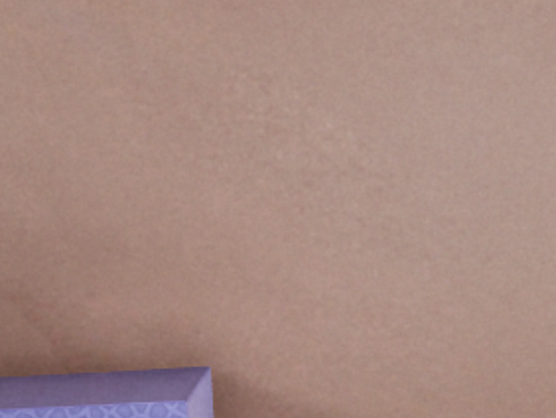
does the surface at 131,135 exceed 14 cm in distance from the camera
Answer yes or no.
yes
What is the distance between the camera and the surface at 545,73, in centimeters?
32.1 cm
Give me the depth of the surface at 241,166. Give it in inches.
12.7 in
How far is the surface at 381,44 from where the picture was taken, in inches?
12.7 in
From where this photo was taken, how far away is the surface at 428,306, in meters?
0.321 m
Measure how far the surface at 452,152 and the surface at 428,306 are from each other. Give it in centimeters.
4.2 cm
